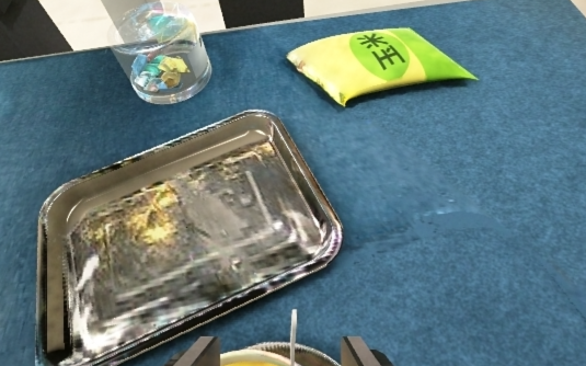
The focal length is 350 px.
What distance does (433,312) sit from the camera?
0.27 metres

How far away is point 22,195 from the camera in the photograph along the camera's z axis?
36.5cm

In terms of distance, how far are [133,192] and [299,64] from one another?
239 mm

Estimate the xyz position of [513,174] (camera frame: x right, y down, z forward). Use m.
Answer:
(0.209, -0.007, 0.332)

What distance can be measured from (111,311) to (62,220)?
0.371 ft

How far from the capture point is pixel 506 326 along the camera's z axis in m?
0.26

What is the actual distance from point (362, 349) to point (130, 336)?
235mm

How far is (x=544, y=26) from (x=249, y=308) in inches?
19.27

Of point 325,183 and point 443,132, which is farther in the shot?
point 443,132

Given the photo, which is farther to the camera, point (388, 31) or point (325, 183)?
point (388, 31)

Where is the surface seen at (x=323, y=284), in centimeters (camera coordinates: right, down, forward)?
(2.6, 8.5, 28.9)

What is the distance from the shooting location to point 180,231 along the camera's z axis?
0.33 metres

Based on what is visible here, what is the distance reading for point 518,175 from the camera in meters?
0.33

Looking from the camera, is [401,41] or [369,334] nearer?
[369,334]

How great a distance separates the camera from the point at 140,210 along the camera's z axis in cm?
34.2

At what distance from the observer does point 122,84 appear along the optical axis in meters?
0.45

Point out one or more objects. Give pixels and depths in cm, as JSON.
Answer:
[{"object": "silver tray", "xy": [114, 218], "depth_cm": 34.0}, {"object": "clear plastic jar", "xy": [165, 39], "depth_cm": 37.9}, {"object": "yellow green snack bag", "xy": [401, 55], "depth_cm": 39.2}]

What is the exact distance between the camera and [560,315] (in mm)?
262
